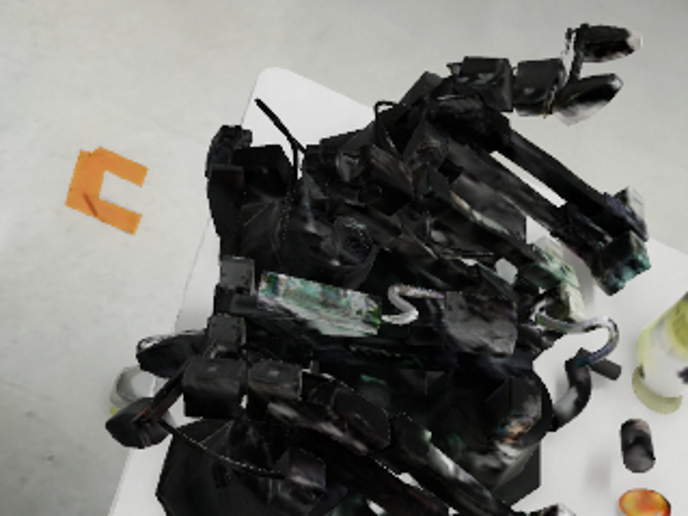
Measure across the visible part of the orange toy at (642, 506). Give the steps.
Actual size ≈ 4.8 cm
Opposite edges: (618, 506), (670, 506)
Size in pixels = 670 − 618 = 52 px
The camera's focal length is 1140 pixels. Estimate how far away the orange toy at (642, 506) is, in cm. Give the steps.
Depth = focal length × actual size / size in pixels = 1140 × 4.8 / 52 = 105.2 cm
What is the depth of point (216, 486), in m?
0.872
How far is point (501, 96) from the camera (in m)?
1.043
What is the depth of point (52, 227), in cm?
181.3
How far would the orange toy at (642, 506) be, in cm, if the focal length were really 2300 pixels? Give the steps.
Depth = focal length × actual size / size in pixels = 2300 × 4.8 / 52 = 212.3 cm
